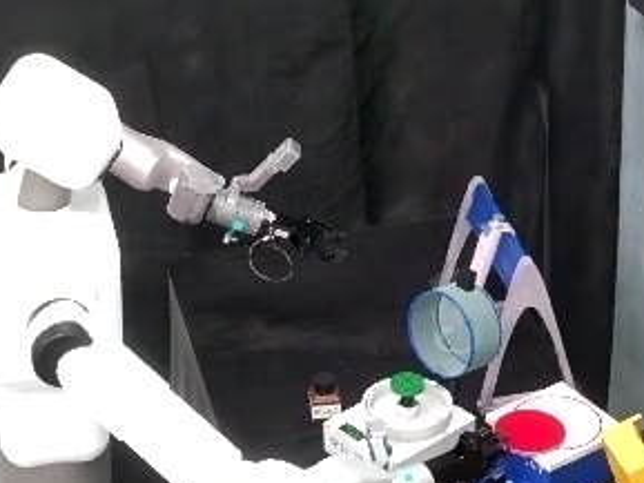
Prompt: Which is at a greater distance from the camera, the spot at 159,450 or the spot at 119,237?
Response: The spot at 119,237

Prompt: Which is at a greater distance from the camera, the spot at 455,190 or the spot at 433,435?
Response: The spot at 455,190

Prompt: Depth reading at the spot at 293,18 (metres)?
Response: About 2.87 meters

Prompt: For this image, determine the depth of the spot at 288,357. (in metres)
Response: About 2.76 meters

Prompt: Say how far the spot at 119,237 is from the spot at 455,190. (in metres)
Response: About 0.65 meters

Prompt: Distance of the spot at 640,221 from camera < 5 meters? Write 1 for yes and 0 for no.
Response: 1

